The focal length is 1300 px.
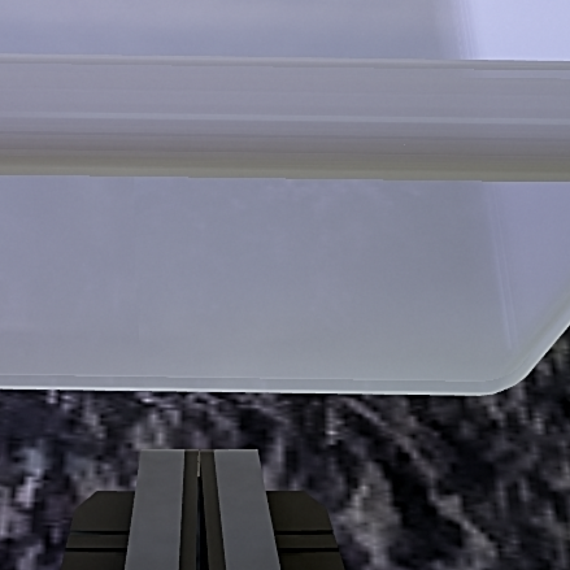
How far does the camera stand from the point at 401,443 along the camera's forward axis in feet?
1.103

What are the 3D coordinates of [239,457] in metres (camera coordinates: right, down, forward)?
(-0.005, 0.019, 0.148)

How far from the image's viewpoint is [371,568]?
0.320m

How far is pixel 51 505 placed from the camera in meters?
0.320

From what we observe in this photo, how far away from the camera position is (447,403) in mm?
343

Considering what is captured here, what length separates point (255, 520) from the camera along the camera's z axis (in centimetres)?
13.2

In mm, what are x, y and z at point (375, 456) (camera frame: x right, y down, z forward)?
(22, 43, 334)

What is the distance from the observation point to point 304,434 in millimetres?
335

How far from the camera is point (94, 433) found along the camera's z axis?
0.330m

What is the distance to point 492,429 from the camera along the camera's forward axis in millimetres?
341

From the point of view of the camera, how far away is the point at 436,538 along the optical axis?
0.325 meters
